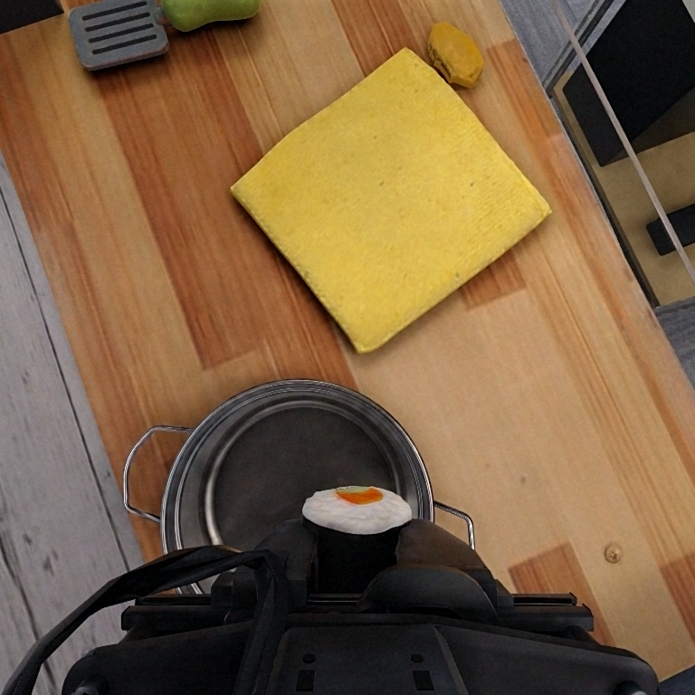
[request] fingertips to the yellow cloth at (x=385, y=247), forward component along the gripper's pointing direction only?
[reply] Approximately 4.2 centimetres.
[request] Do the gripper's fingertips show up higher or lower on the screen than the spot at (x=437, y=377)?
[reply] The gripper's fingertips are lower in the photo.
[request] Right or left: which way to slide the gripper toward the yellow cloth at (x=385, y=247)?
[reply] Right, I think.
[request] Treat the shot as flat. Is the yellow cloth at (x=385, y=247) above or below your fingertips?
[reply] In the shot, the yellow cloth at (x=385, y=247) is above the fingertips.
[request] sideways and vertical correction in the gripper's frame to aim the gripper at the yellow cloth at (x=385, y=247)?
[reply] You'd move 1.4 centimetres to the right and 11.6 centimetres up.
